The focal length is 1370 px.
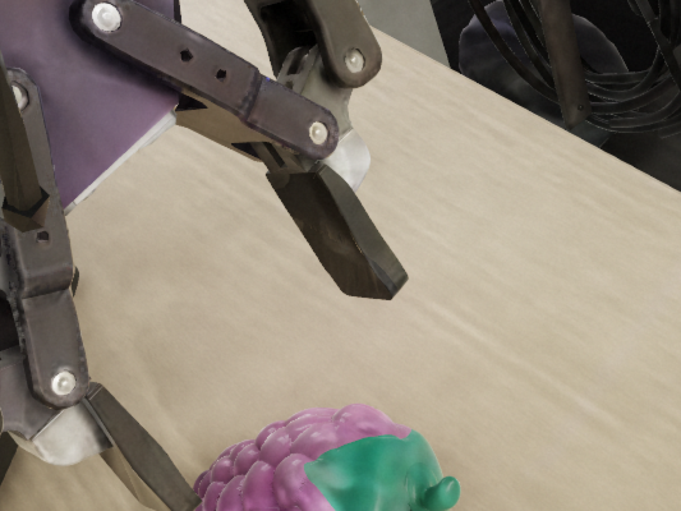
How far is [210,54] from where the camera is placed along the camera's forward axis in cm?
28.4

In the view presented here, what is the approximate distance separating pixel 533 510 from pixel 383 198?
140mm

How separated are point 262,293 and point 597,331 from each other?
0.112m

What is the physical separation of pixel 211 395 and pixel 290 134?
0.133 meters

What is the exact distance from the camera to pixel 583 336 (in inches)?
14.99

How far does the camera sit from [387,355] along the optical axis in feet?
1.310

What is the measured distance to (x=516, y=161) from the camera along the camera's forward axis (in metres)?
0.444

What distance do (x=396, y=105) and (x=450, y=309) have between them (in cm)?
10.8

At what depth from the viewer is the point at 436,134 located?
0.468 m

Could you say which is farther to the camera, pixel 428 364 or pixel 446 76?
pixel 446 76

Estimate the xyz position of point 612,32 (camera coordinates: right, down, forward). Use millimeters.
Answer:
(350, -287, 1762)

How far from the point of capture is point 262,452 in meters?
0.332

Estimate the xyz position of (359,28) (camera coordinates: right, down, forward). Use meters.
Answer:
(0.004, -0.051, 0.310)

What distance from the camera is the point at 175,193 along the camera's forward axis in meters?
0.491

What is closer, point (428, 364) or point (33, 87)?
point (33, 87)

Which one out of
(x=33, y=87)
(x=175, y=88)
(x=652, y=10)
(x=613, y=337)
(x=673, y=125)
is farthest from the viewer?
(x=673, y=125)

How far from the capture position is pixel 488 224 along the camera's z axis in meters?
0.427

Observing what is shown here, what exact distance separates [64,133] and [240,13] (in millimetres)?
304

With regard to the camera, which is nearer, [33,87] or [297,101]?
[33,87]

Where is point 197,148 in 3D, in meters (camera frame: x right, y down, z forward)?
(-0.053, -0.039, 0.507)

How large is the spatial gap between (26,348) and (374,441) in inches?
3.49

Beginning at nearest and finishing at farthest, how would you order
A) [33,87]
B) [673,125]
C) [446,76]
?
1. [33,87]
2. [446,76]
3. [673,125]

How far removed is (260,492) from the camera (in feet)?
1.064
